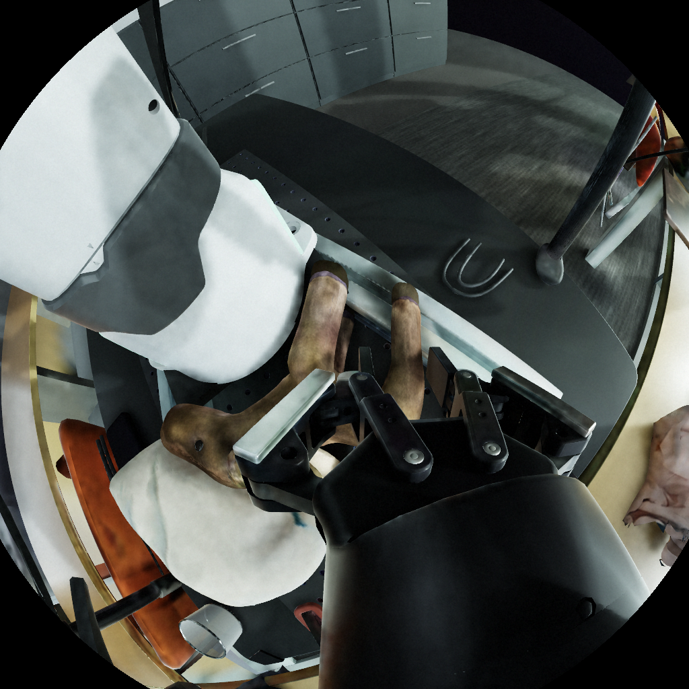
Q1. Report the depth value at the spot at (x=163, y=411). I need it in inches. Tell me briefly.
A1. The scene depth at the spot at (x=163, y=411) is 8.3 in.

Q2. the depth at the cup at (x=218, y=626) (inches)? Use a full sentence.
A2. Measured from the camera, the cup at (x=218, y=626) is 6.1 in away.

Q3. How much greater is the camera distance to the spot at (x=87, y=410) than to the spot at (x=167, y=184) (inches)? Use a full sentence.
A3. The additional distance from the camera to the spot at (x=87, y=410), beyond the spot at (x=167, y=184), is 41.7 in.

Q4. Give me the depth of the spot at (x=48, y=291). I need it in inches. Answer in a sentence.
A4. The camera's distance to the spot at (x=48, y=291) comes out to 2.4 in.

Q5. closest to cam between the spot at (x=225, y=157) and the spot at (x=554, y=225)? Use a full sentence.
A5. Comparing how far the spot at (x=225, y=157) and the spot at (x=554, y=225) are from the camera, the nearer is the spot at (x=225, y=157).

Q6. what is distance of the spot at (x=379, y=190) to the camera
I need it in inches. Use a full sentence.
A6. The range from the camera to the spot at (x=379, y=190) is 11.9 in.

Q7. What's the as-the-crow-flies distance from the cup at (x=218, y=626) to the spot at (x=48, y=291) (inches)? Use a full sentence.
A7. Measured point to point, the cup at (x=218, y=626) and the spot at (x=48, y=291) are 13.1 in apart.

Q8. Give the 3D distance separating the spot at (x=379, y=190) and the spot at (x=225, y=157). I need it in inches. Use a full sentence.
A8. The distance separating the spot at (x=379, y=190) and the spot at (x=225, y=157) is roughly 12.7 in.

